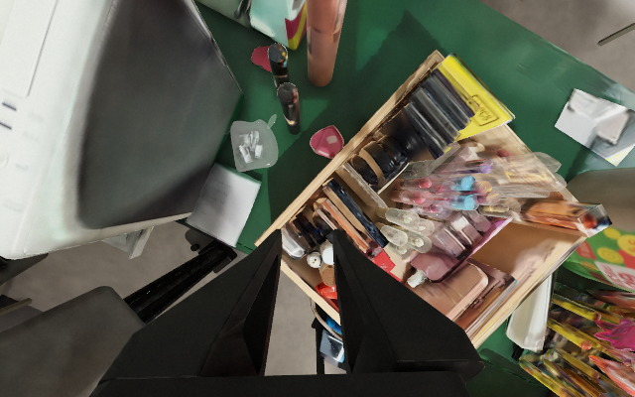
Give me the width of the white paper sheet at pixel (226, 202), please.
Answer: 3.0 inches.
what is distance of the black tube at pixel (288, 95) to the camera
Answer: 7.3 inches.
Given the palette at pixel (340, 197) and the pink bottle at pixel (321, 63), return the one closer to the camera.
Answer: The palette.
